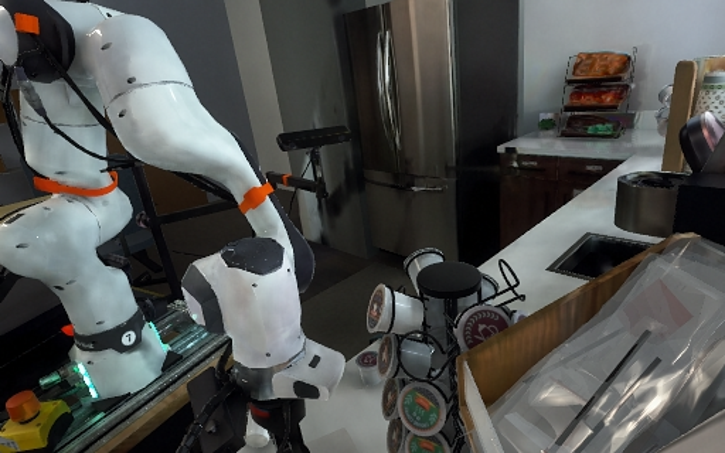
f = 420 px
**what is distance of the clear pack located at [663, 377] to the camera**
9.5 inches

**what is distance of the spot at pixel [13, 364] to the camera**
31.0 inches

**what is distance of the spot at pixel [293, 419] to the camera**
20.3 inches

**what is distance of the spot at pixel [0, 377] to the camera**
30.3 inches

**what is distance of the spot at pixel [411, 309] to the camera**
16.3 inches

**what is distance of the spot at pixel [135, 314] to the camera**
31.9 inches

**Distance between the spot at pixel [293, 419] and the clear pack located at [663, 377] please**
16.1 inches

